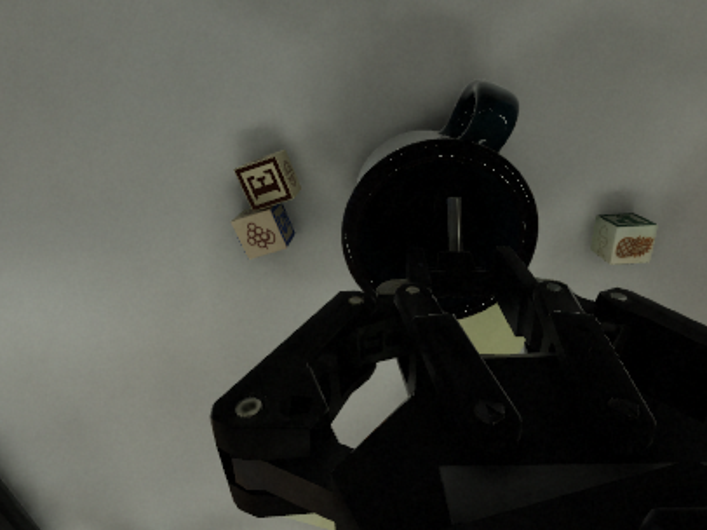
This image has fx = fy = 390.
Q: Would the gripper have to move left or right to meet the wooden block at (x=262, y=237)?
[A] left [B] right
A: A
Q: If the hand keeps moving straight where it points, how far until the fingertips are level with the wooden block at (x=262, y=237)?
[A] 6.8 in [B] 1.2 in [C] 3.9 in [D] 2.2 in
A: C
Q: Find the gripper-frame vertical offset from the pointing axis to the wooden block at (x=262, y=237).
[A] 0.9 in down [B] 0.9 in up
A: A
